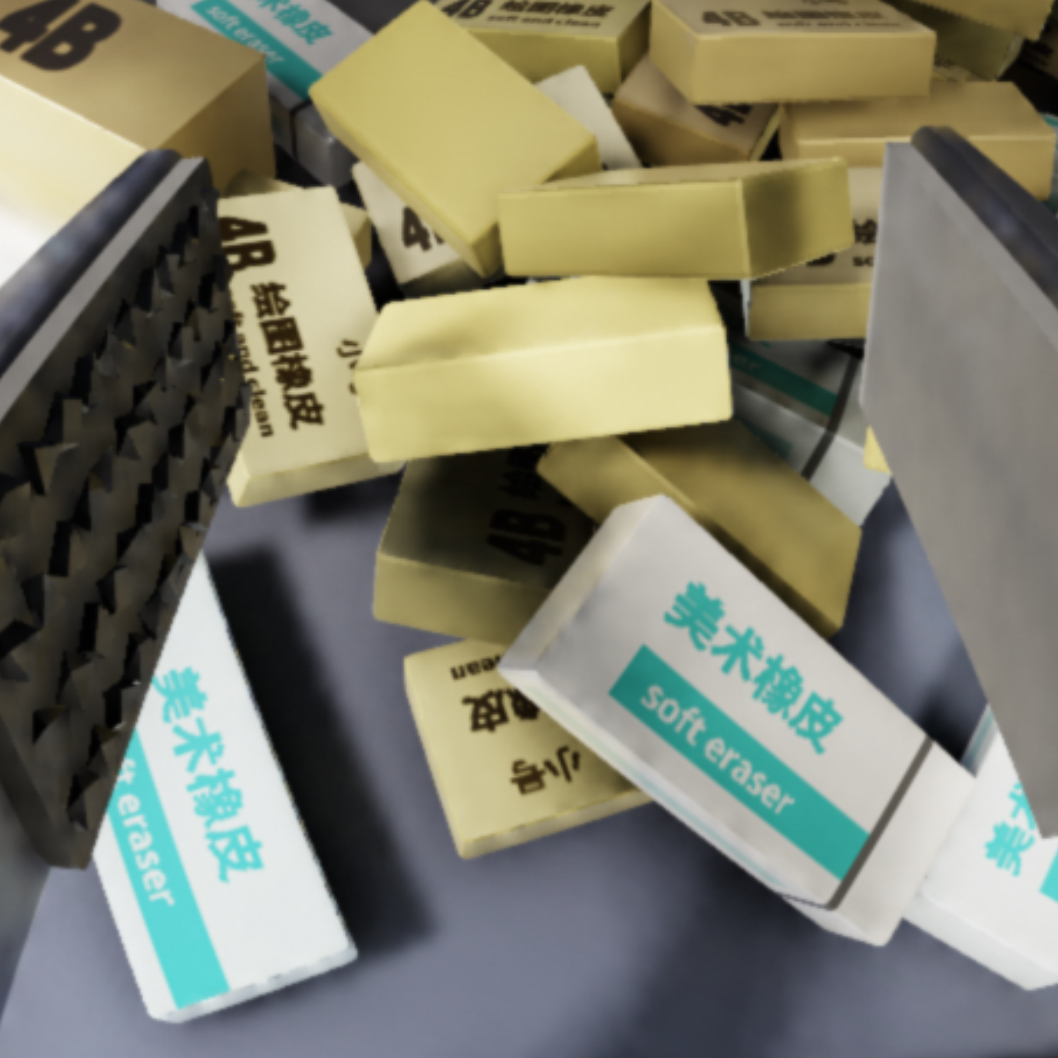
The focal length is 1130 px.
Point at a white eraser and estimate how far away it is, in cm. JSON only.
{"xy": [797, 753], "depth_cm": 10.7}
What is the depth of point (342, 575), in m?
0.14
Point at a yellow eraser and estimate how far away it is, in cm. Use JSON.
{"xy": [456, 360], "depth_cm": 10.9}
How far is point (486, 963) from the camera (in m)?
0.11
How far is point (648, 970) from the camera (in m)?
0.11
